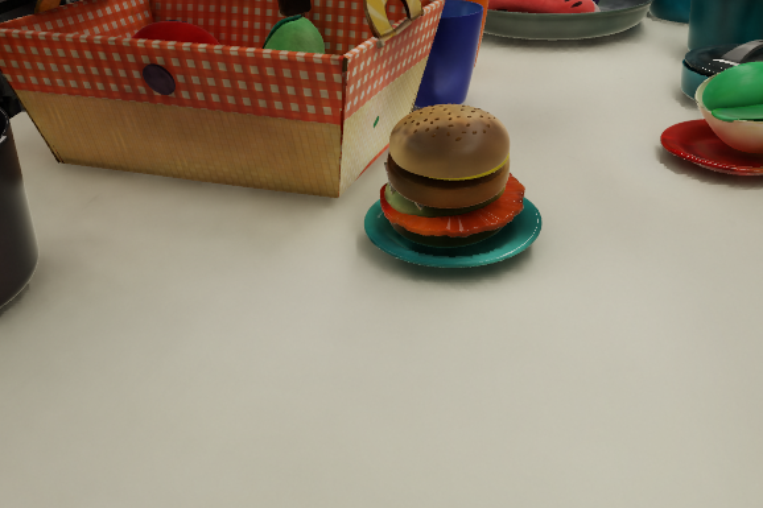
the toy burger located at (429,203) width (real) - 7 cm.
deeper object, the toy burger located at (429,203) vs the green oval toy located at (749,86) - The green oval toy.
